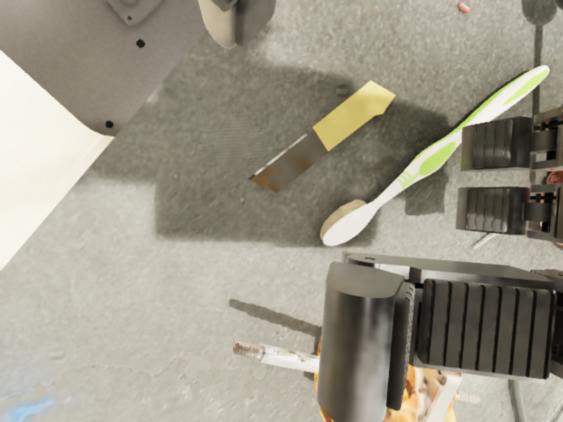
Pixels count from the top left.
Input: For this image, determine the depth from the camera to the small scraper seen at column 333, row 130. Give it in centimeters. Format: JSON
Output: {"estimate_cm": 16.0}
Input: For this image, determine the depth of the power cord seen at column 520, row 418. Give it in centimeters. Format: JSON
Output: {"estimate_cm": 22.5}
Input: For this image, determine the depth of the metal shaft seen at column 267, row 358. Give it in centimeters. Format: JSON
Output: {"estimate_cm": 12.4}
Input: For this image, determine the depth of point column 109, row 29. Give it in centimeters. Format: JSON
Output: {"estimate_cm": 41.9}
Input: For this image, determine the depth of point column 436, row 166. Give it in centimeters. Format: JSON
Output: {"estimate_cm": 16.0}
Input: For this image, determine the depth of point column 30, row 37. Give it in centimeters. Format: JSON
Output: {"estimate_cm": 40.1}
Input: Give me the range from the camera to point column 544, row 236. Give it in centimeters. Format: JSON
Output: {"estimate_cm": 11.3}
